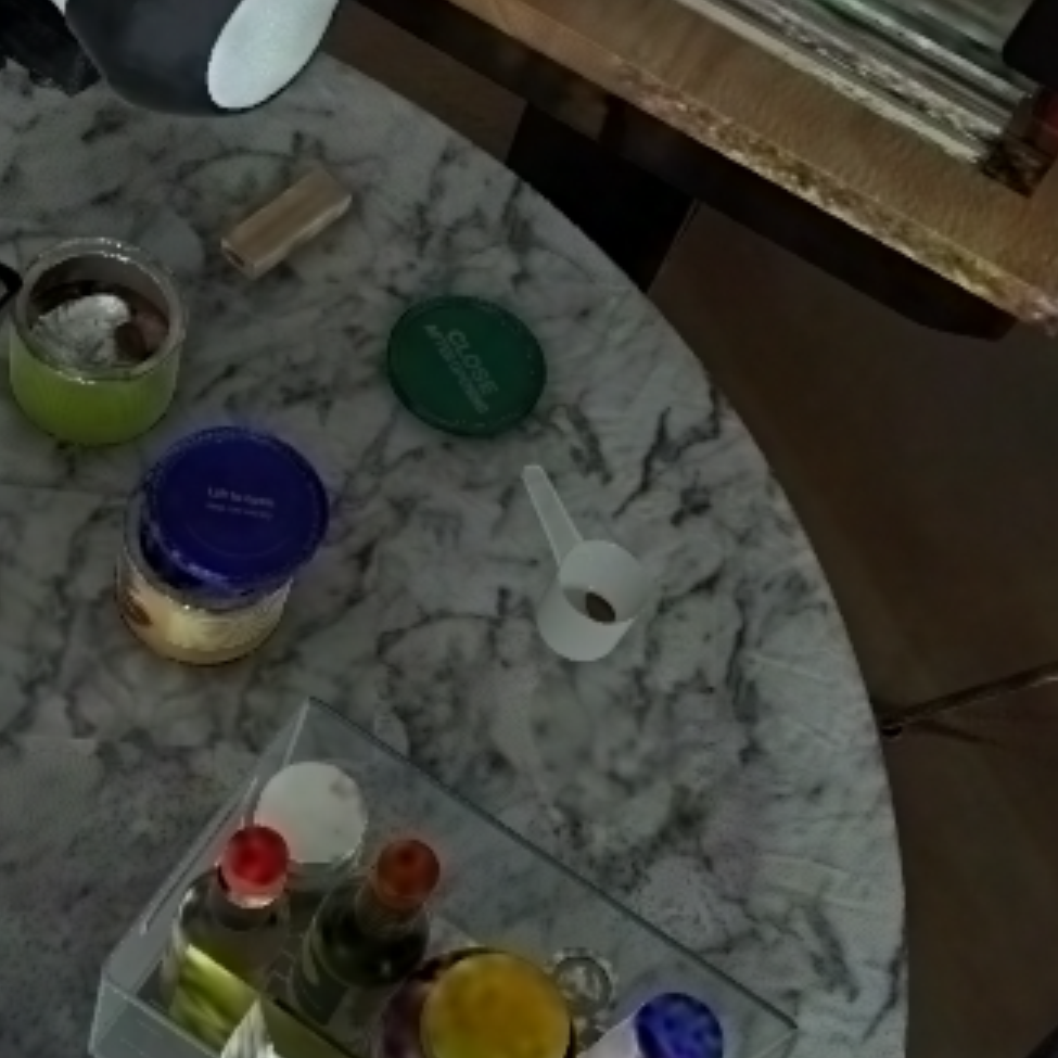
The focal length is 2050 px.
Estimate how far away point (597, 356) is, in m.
1.129
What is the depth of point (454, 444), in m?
1.084
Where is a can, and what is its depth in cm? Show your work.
Position in the image: (60, 392)
Edge pixels: (76, 445), (112, 238)
Apparent size = sqrt((112 - 76)**2 + (445 - 238)**2) = 210 px
Actual size ~ 10.5 cm
Depth = focal length * actual size / apparent size = 2050 * 10.5 / 210 = 102.5 cm
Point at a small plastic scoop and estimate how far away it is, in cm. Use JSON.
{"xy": [629, 597], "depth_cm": 104.0}
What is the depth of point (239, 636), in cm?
97.5
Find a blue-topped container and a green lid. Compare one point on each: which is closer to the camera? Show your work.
Blue-topped container: at (249, 542), depth ~ 95.6 cm
Green lid: at (447, 353), depth ~ 110.3 cm
Compare the depths: 95.6 < 110.3
Closer: blue-topped container
